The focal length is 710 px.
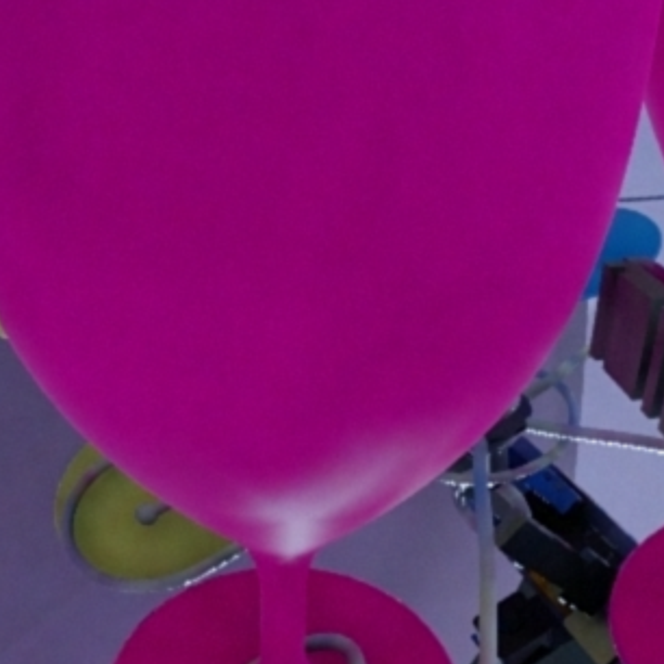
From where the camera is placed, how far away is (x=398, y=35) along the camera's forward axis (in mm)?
38

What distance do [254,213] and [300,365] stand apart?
13 millimetres

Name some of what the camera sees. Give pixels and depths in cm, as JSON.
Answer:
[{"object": "silver metal wine glass rack", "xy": [484, 474], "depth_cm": 17.7}]

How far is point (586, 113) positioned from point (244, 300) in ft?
0.09

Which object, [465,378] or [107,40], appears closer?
[107,40]

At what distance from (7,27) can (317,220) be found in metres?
0.02

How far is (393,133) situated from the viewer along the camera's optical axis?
42 mm

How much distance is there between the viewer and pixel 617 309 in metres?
0.08

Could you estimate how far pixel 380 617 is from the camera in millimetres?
157

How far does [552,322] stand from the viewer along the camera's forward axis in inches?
2.46

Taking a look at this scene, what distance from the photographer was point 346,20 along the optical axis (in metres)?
0.04

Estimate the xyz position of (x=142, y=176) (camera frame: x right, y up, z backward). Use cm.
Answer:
(-1.2, 1.0, -4.3)

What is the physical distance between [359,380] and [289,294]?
0.01m

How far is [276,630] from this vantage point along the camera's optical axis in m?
0.12

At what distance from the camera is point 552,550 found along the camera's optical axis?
0.21m

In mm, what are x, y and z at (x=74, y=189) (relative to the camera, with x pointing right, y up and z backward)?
(-17, 9, -45)
